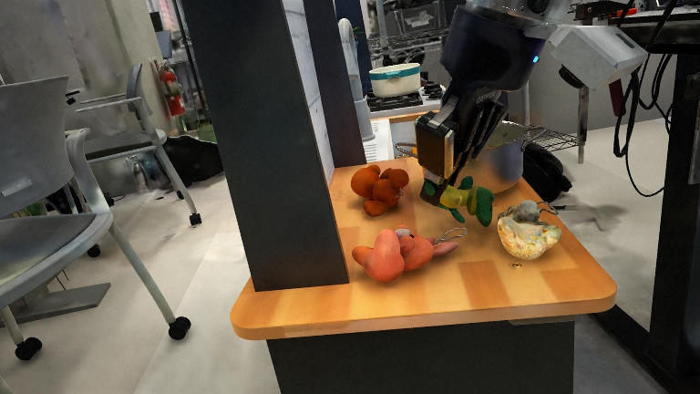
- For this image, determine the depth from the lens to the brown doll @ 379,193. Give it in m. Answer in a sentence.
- From the lens, the brown doll @ 379,193 is about 0.504 metres away.
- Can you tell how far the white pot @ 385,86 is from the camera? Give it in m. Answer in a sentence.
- The white pot @ 385,86 lies at roughly 1.037 metres from the camera.
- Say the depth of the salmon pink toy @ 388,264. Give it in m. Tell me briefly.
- The depth of the salmon pink toy @ 388,264 is 0.349 metres.
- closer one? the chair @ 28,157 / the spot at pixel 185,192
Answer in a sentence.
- Checking the chair @ 28,157 against the spot at pixel 185,192, the one with less depth is the chair @ 28,157.
